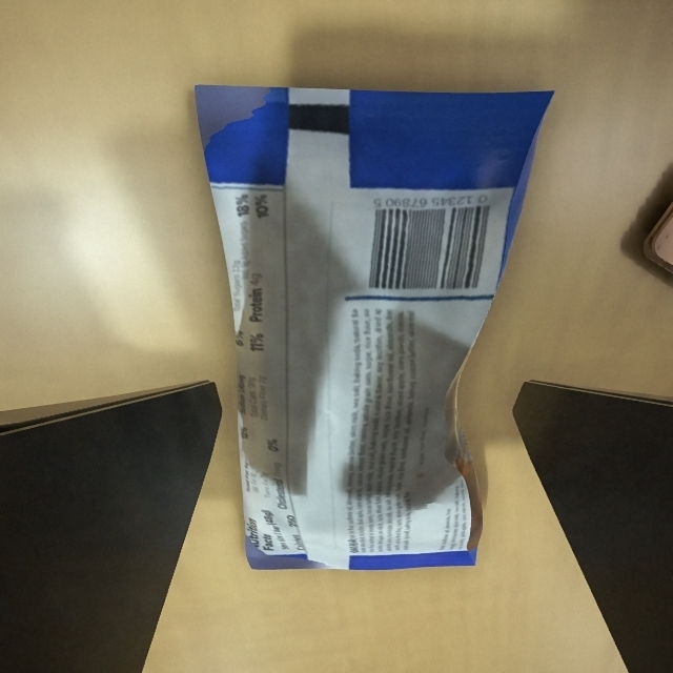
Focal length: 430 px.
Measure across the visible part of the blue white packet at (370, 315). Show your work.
Actual size ≈ 13.2 cm
Edge pixels: (366, 569), (374, 90)
Size in the image = √((374 - 366)² + (569 - 90)²) = 479 px
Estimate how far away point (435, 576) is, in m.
0.154
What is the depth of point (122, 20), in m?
0.090
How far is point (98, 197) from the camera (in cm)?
10.1
